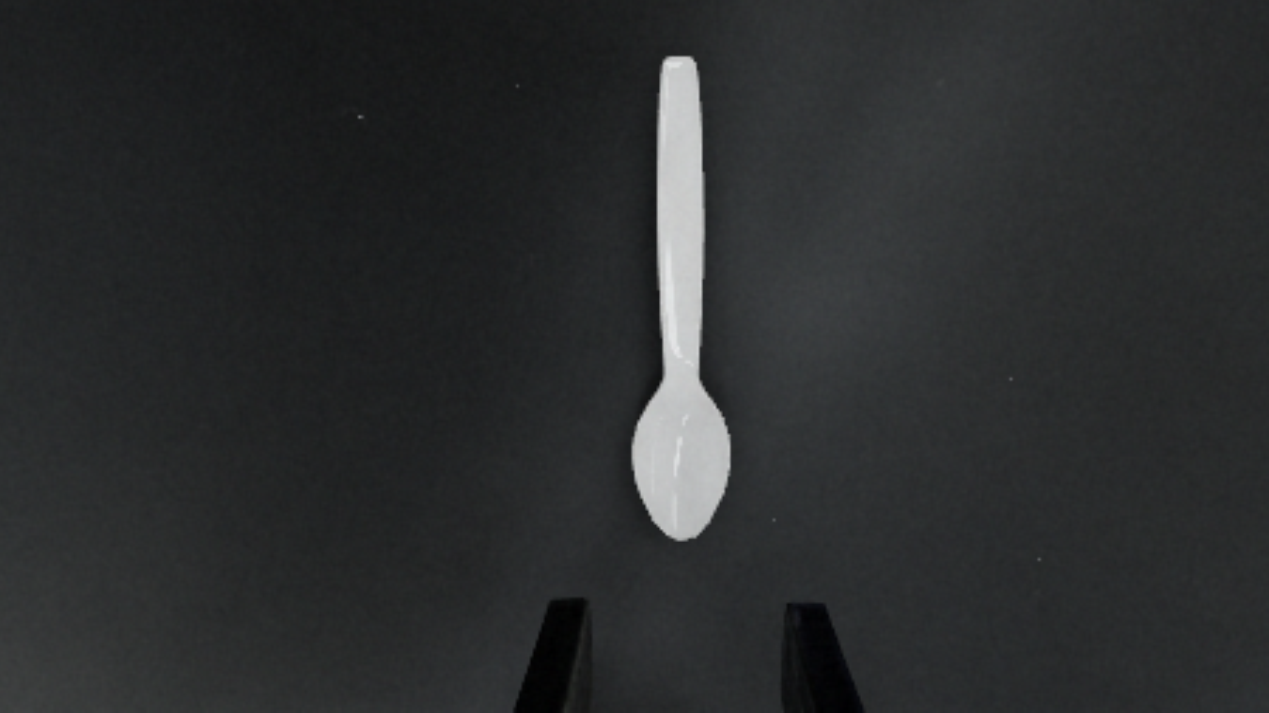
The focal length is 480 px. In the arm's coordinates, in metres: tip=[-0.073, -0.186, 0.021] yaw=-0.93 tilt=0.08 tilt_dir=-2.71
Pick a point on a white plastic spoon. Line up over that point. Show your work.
White plastic spoon: at (666, 463)
Where the gripper would land: (682, 427)
Offset right in the image ≈ -0.005 m
Offset up in the image ≈ -0.012 m
Image right, in the arm's axes = (cos(yaw), sin(yaw)) = (cos(-0.93), sin(-0.93)) = (0.598, -0.802)
Image up, in the arm's axes = (-sin(yaw), cos(yaw)) = (0.802, 0.598)
Move = offset right × image right + offset up × image up = -0.005 × (0.598, -0.802) + (-0.012) × (0.802, 0.598) = (-0.013, -0.003) m
Target = tip + move = (-0.073, -0.186) + (-0.013, -0.003) = (-0.086, -0.189) m
Distance to move = √((-0.013)² + (-0.003)²) = 0.013 m
Lined up before moving (within 0.02 m)? 0.013 < 0.02, so yes
